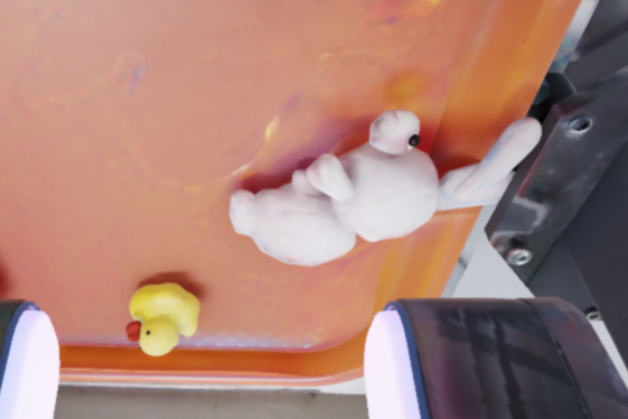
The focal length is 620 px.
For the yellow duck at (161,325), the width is 3.0 cm.
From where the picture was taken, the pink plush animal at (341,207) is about 21.4 cm away.
